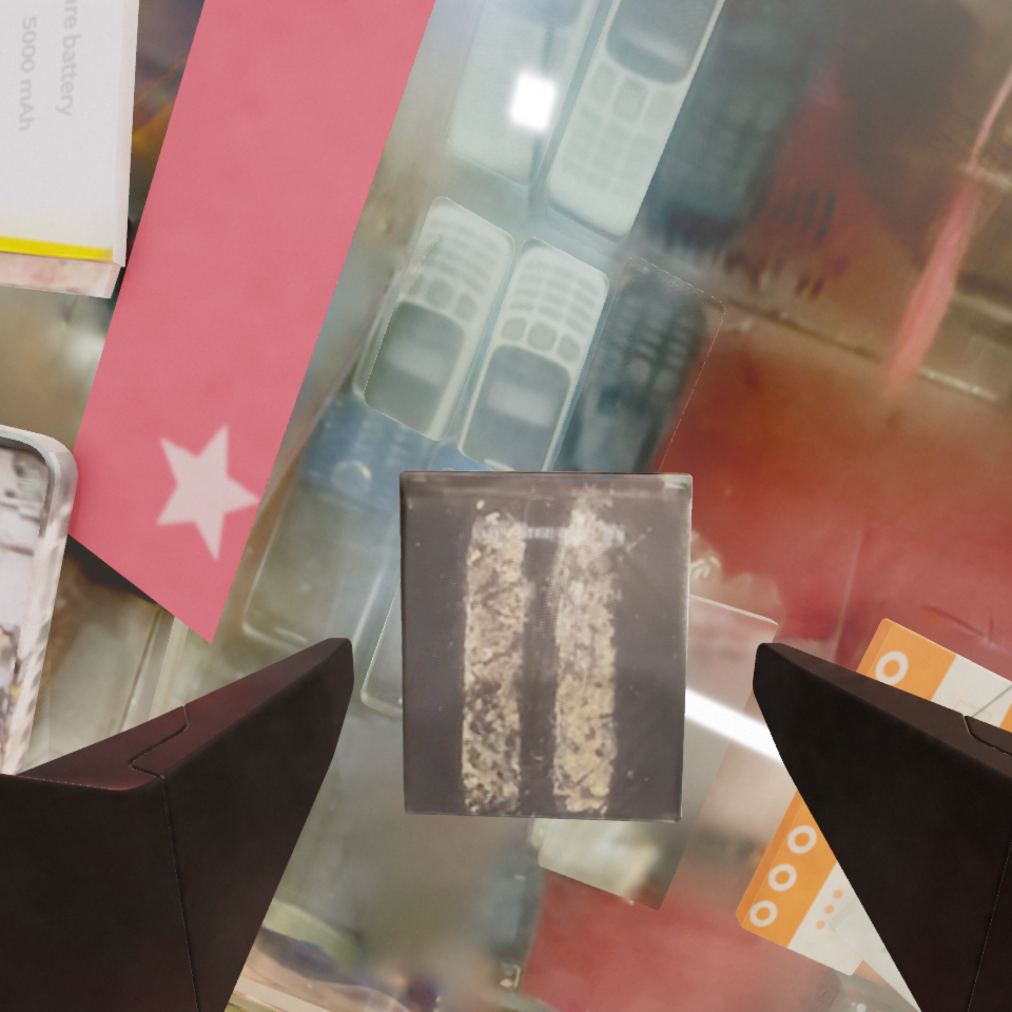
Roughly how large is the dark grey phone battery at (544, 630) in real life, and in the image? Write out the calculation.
Actual size ≈ 7.4 cm
Opposite edges: (542, 817), (546, 471)
Size in pixels = √((546 - 542)² + (817 - 471)²) = 346 px
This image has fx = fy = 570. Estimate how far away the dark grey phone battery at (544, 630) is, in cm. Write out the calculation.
Distance = focal length · actual size / size in pixels = 570 · 7.4 / 346 = 12.2 cm
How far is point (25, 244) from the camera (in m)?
0.12
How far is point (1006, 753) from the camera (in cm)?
6.5
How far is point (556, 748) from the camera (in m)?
0.12
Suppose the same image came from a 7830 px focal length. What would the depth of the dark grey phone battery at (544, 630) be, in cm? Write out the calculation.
Distance = focal length · actual size / size in pixels = 7830 · 7.4 / 346 = 167.5 cm
